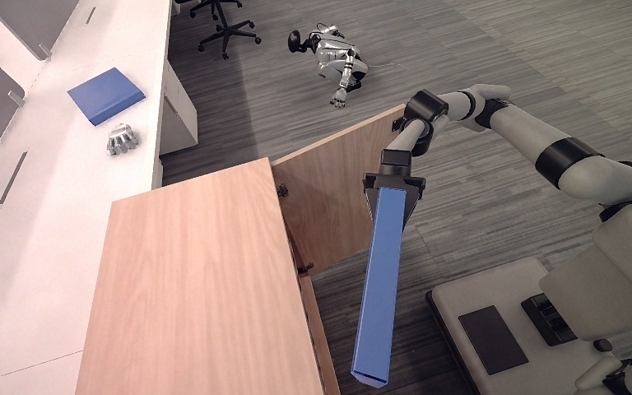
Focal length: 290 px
The z-distance from the camera to the blue folder at (x=388, y=262) is 347 millimetres.
Pixel (x=413, y=350) lies at roughly 1233 millimetres from the camera.
In this image, the depth of pixel (x=234, y=154) is roughly 2060 millimetres.
The camera depth at pixel (x=115, y=247) is 654 millimetres.
Comparing how far pixel (x=96, y=240) and pixel (x=527, y=288) are from the camera, the farther is pixel (x=527, y=288).
